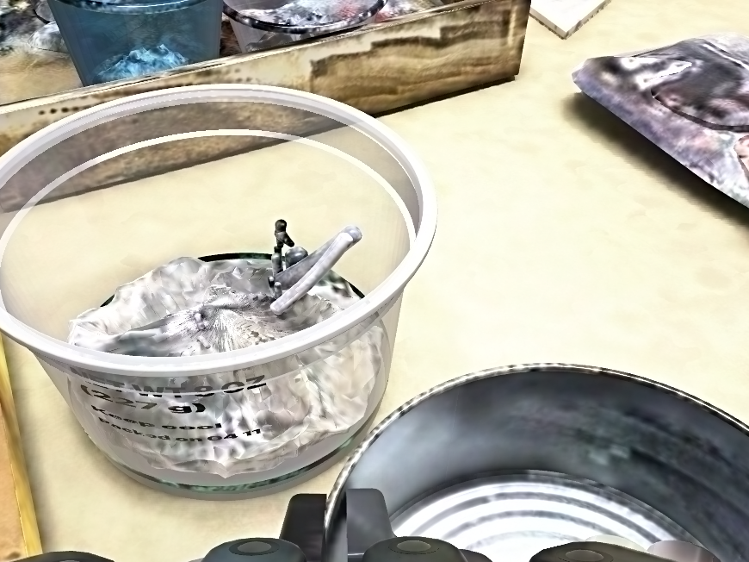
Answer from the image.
A gripper closing on the clear tub needs an opening of about 11.1 centimeters.
